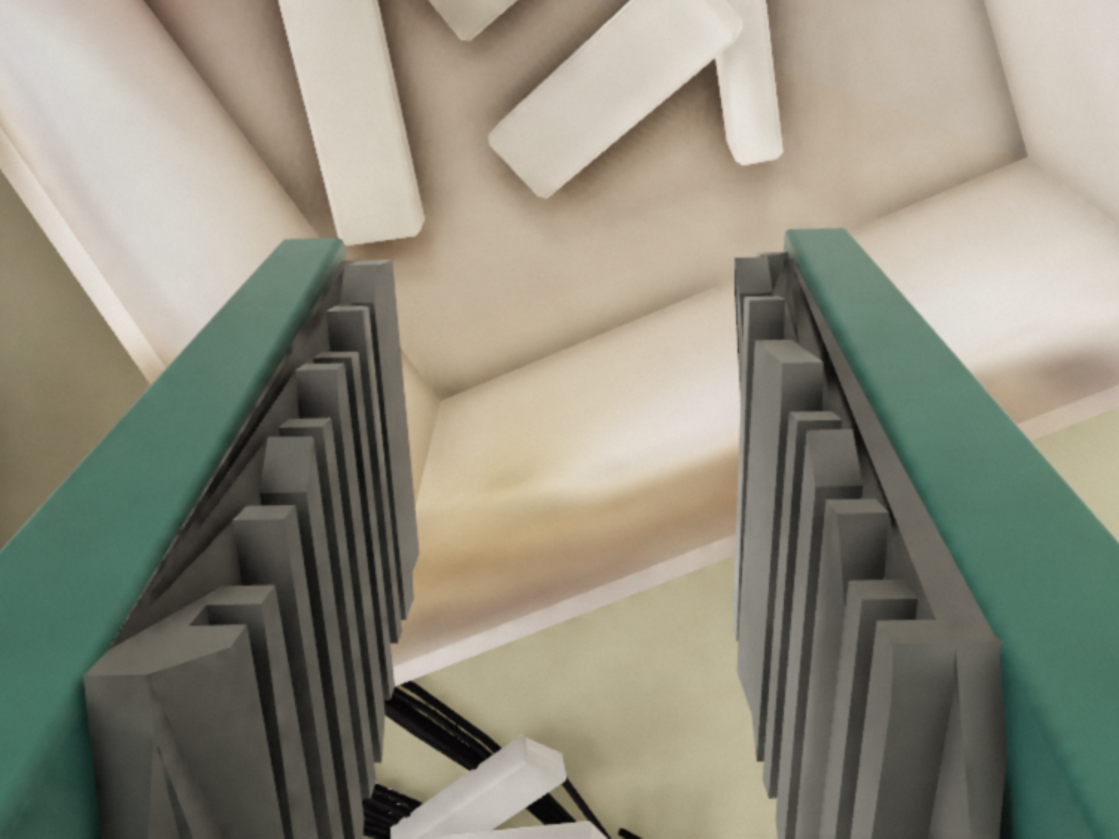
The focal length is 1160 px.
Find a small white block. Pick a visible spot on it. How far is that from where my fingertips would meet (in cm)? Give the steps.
Where the fingertips would meet: pixel (568, 405), depth ≈ 8.1 cm
Small white block: pixel (374, 201), depth ≈ 14.2 cm
Forward = object depth - fingertip depth = 14.2 - 8.1 = 6.1 cm
Right of the fingertips ≈ -2.4 cm
Down from the fingertips ≈ -2.5 cm
Distance = sqrt(forward^2 + right^2 + down^2) = sqrt(6.1^2 + (-2.4)^2 + (-2.5)^2) = 7.0 cm
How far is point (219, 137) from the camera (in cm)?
13.8
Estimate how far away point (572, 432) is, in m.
0.14
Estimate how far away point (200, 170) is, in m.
0.13
